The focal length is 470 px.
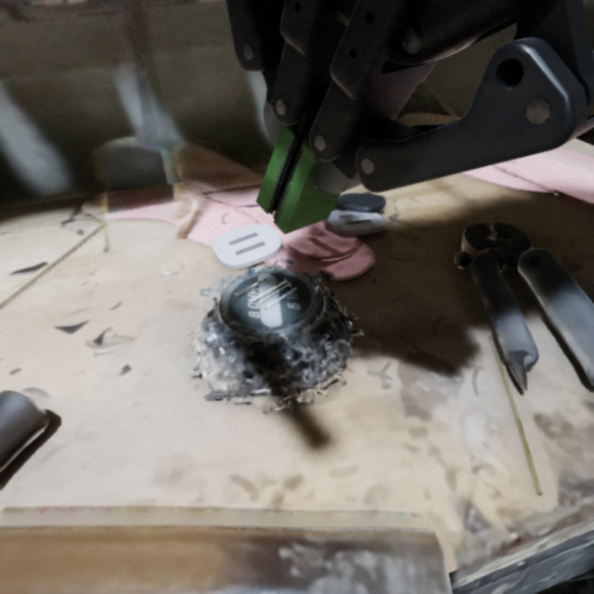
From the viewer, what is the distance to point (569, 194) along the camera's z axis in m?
0.380

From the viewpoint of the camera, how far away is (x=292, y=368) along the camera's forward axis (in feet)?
0.714

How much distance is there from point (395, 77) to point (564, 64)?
44 millimetres

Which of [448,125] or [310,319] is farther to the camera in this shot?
[310,319]

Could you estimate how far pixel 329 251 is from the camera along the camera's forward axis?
12.77 inches

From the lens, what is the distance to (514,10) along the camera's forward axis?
0.097 metres

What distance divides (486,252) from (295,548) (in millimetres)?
218

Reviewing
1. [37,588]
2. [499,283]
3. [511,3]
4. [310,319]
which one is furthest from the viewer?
[499,283]

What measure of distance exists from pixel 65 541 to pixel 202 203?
0.291 m

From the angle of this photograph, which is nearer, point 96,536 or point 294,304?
point 96,536

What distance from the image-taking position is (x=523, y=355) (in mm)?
228

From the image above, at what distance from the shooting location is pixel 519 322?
243 mm

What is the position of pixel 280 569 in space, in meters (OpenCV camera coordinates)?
(-0.005, 0.084, 0.144)

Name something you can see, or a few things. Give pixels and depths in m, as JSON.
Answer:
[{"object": "white buckle", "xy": [232, 245], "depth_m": 0.332}, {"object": "pale pink flat cutout", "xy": [216, 223], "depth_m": 0.369}]

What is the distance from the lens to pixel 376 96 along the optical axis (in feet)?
0.427

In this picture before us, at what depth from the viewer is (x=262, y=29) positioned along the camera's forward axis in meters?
0.143

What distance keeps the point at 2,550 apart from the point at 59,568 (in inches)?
0.86

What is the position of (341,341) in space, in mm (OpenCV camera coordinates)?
(22, 22, 237)
